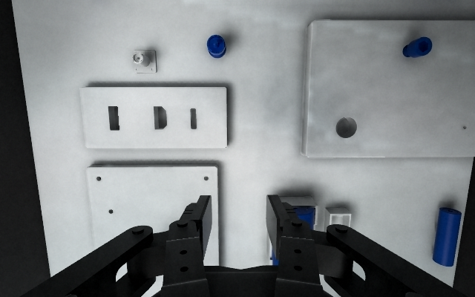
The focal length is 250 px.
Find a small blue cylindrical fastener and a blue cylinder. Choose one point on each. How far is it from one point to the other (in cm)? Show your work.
Small blue cylindrical fastener: pixel (418, 50), depth ≈ 17.4 cm
Blue cylinder: pixel (441, 254), depth ≈ 22.0 cm
Offset across the image ≈ 17.2 cm
Depth offset = 22.0 - 17.4 = 4.6 cm
Total distance = sqrt(offset across the image^2 + depth offset^2) = sqrt(17.2^2 + 4.6^2) = 17.8 cm
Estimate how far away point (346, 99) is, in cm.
19.4
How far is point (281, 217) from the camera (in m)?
0.12
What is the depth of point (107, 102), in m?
0.20
